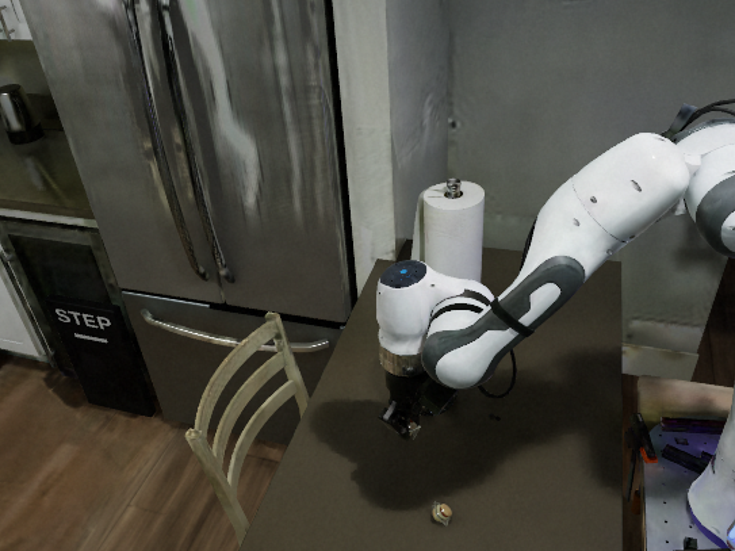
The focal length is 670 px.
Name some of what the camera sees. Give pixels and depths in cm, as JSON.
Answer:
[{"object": "folded step stool", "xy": [104, 377], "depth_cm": 260.1}, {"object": "wooden chair", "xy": [230, 363], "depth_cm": 157.2}]

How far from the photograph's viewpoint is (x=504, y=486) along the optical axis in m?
1.26

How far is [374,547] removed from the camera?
46.05 inches

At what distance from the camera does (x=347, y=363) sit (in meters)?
1.55

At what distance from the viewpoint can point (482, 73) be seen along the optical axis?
2207 millimetres

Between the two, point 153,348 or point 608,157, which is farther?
point 153,348

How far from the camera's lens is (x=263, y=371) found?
5.511ft

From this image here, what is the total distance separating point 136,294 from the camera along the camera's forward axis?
2205mm

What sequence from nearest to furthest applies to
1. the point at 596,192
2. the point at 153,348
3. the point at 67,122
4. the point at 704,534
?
the point at 596,192 < the point at 704,534 < the point at 67,122 < the point at 153,348

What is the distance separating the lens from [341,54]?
1562 mm

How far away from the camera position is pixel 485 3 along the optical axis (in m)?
2.08

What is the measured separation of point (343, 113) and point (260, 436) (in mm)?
1330

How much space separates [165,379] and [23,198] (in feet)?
2.63

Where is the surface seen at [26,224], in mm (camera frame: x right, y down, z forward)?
(-1212, -183, 2343)

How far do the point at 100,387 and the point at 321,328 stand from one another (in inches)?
45.62

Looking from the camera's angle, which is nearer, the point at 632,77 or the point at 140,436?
the point at 632,77

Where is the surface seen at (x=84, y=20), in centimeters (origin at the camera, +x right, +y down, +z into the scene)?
(-70.0, -63.0, 164.8)

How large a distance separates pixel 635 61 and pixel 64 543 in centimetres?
241.3
